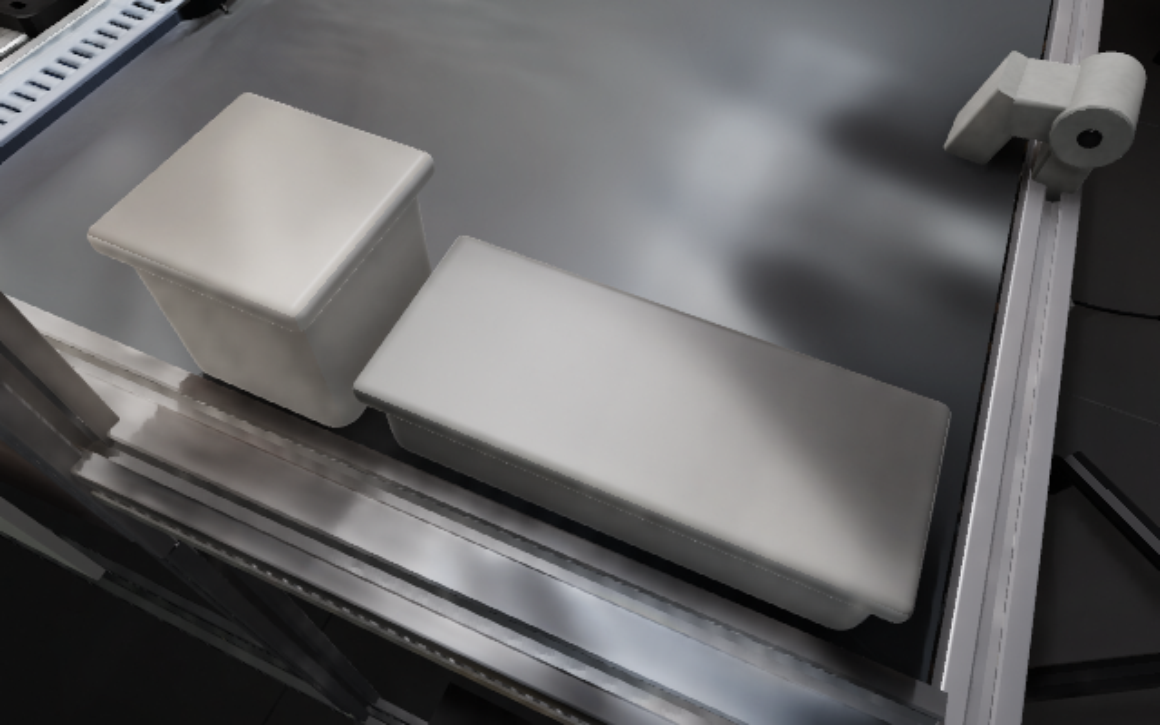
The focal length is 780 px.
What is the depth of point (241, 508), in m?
0.321
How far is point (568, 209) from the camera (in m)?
0.422
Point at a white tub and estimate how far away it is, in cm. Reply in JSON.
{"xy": [294, 247], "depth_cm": 27.4}
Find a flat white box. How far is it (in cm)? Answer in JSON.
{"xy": [542, 383], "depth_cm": 29.4}
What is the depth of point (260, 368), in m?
0.312
